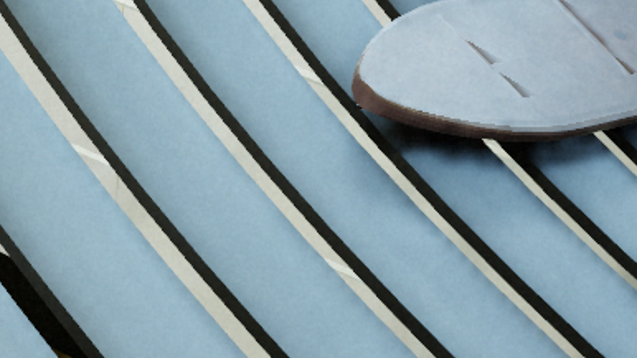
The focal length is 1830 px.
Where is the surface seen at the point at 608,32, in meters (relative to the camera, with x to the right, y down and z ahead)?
(0.054, -0.027, 0.339)

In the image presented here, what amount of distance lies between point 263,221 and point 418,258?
25 mm

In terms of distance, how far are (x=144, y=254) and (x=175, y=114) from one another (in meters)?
0.038

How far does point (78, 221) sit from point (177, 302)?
0.020 meters

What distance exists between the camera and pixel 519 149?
0.317m

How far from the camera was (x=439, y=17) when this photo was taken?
32.0 centimetres

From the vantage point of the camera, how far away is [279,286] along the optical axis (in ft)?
0.840

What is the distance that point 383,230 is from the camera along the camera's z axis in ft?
0.915

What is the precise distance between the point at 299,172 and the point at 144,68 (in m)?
0.031

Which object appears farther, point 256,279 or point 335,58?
point 335,58

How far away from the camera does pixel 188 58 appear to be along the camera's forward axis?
0.985 ft

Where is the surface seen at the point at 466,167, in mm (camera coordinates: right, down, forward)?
(25, -2, 304)

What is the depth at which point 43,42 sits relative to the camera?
11.34 inches

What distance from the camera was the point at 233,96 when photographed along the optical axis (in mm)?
296

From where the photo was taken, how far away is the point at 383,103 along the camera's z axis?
293 mm

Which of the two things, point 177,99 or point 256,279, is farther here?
point 177,99

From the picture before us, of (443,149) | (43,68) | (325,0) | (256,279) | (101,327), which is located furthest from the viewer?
(325,0)

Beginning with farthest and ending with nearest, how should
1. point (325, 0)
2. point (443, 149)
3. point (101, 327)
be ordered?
point (325, 0), point (443, 149), point (101, 327)

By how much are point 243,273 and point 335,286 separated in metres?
0.014

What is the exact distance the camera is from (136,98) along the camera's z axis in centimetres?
28.4

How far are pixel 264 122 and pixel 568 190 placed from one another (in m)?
0.056

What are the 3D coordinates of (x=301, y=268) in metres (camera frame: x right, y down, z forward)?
(-0.002, 0.013, 0.262)
